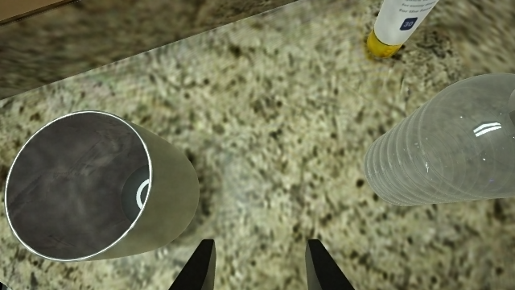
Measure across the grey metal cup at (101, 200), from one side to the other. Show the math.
Physical size ≈ 8.1 cm
Edges: (95, 110), (106, 259)
Size in pixels = sqrt((106 - 95)^2 + (259 - 110)^2) = 149 px
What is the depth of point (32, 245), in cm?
14.4
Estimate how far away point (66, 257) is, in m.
0.144
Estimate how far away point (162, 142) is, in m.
0.182
